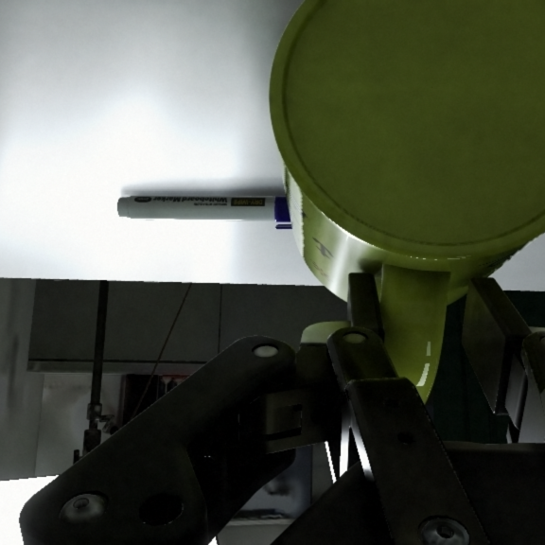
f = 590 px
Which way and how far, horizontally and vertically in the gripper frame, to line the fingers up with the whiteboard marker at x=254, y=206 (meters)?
0.069 meters to the left, then 0.021 meters down
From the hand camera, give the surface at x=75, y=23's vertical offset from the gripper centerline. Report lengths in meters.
0.076 meters up
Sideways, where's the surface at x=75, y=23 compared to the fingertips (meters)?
0.106 meters to the left
